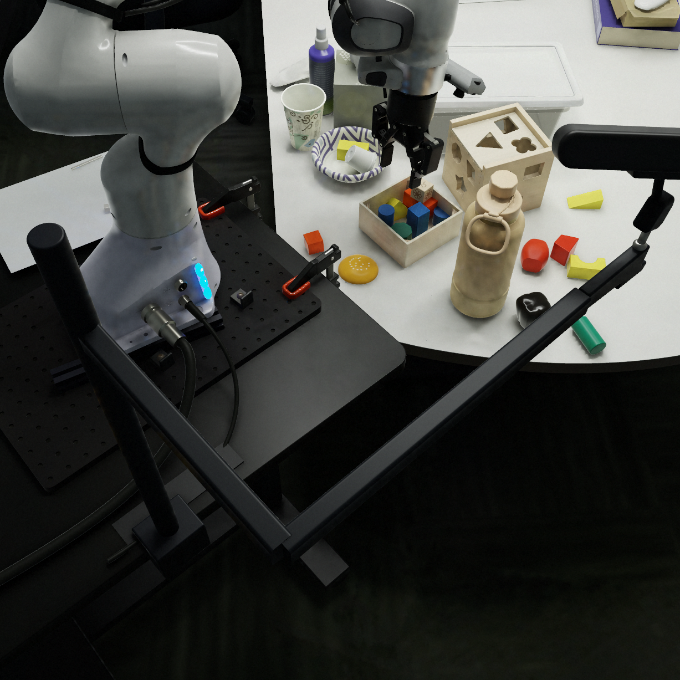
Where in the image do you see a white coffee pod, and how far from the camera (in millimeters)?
[364, 157], 1517 millimeters

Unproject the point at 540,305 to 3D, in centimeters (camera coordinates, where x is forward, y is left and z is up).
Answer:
(130.5, -32.5, 5.6)

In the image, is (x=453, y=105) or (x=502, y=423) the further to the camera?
(x=502, y=423)

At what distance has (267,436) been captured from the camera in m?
1.058

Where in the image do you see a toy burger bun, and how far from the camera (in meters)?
(352, 271), 1.396 meters

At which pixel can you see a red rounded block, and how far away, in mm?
(533,256), 1386 mm

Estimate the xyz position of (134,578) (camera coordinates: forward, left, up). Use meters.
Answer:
(1.711, 0.439, -0.511)

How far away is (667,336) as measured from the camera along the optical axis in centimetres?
133.4

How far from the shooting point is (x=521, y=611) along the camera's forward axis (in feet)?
5.921

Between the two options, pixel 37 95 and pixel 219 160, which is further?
pixel 219 160

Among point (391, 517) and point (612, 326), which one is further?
point (391, 517)

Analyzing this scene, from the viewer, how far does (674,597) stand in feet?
5.984

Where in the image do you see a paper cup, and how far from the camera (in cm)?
(307, 113), 151.7 cm

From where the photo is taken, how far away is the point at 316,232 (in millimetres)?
1432

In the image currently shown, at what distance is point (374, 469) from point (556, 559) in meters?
1.459

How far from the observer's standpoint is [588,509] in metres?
1.951

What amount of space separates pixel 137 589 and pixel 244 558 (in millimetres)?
273

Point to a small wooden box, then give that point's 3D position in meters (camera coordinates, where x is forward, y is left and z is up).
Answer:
(407,250), at (1.383, -0.117, 0.155)

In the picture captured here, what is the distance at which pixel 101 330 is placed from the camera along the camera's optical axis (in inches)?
25.05

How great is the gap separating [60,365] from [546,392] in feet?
4.624

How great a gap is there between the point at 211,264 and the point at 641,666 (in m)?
1.311

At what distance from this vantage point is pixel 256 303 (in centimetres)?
117.7
